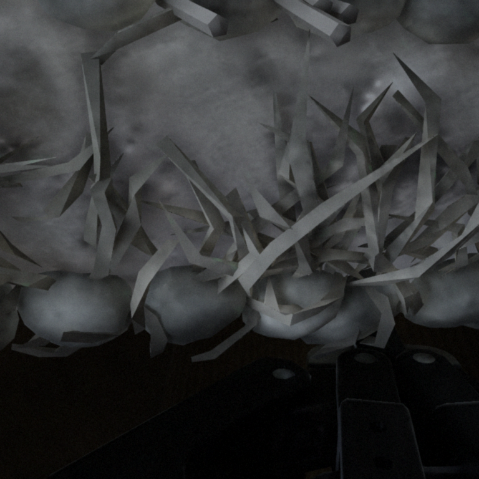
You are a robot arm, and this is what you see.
The spot at (396,326) sits 54 millimeters from the gripper's fingertips.
Measured in the wrist cam image, the spot at (70,387)'s vertical distance from the end effector's aim line is 35 millimeters down.
To reach the spot at (76,424), the hand has to go left.
In the gripper's forward direction, the gap from the tips to the spot at (70,387) measures 19 millimeters.
The up/down move of the end effector in its own frame that lines it up with the spot at (76,424) is 44 millimeters down.
The along-axis distance from the fingertips to the spot at (76,424) works out to 10 millimeters.
From the hand's current position, the spot at (70,387) is to the left.
